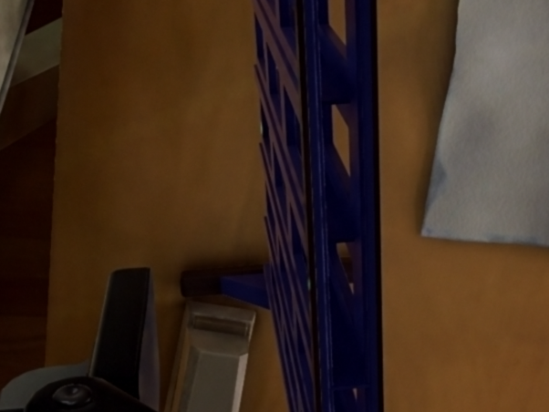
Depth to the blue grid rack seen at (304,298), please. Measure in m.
Its depth is about 0.266 meters.

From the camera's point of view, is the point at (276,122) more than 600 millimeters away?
No

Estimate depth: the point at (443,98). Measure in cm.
Its depth is about 47.0 centimeters.

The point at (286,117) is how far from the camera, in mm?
The point at (286,117) sits about 278 millimeters away.

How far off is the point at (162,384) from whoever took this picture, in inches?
Around 20.1 inches.

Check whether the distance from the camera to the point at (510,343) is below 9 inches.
No

